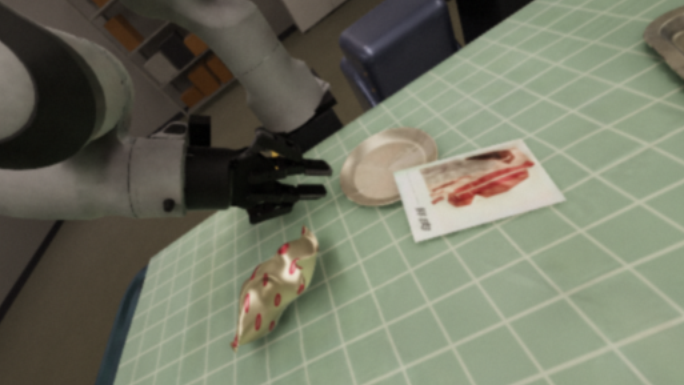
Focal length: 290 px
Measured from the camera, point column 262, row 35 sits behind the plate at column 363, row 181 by 7 centimetres.
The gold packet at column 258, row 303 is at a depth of 31 centimetres.
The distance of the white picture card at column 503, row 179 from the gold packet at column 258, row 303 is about 29 centimetres.
